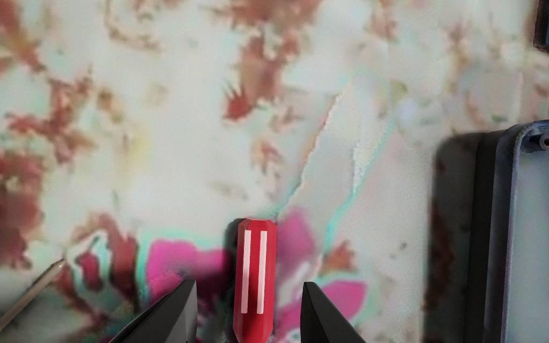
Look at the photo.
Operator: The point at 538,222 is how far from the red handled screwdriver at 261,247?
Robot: Approximately 8.5 centimeters
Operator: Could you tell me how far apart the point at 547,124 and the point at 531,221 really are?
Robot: Approximately 2.9 centimeters
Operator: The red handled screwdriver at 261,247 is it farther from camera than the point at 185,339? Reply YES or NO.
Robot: YES
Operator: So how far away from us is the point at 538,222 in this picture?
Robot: Approximately 13.0 centimeters
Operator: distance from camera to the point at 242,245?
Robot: Approximately 13.8 centimeters
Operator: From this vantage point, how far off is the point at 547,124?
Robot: Approximately 12.6 centimeters
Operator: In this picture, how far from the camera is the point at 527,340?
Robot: Approximately 13.0 centimeters
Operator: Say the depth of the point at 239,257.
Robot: Approximately 13.9 centimeters
